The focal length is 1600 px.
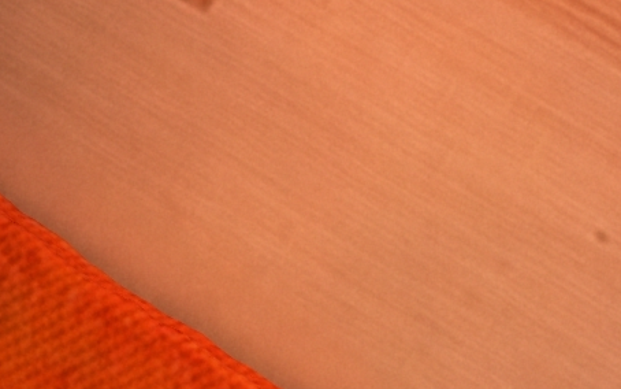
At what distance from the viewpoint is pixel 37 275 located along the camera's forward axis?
26.6cm

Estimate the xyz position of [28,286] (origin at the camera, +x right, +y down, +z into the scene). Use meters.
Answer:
(-0.047, 0.015, 0.266)

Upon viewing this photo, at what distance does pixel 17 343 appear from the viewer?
0.26 meters

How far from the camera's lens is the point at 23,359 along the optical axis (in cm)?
26.3

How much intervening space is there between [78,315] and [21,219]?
0.02m

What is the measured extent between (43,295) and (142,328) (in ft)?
0.06

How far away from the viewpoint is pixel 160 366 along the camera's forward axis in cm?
26.3

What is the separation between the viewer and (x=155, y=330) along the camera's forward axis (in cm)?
26.4

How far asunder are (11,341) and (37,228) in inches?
0.87

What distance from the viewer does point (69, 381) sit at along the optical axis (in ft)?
0.86

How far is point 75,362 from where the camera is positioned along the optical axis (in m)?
0.26

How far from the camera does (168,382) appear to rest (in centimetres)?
26.2

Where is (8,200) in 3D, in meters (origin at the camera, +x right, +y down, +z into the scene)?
(-0.052, 0.001, 0.279)

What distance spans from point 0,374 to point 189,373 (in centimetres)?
3.1

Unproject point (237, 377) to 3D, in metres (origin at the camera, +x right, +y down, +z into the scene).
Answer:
(-0.012, 0.030, 0.263)

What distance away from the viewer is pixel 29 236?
26.9 cm

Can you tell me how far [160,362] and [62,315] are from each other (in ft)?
0.06
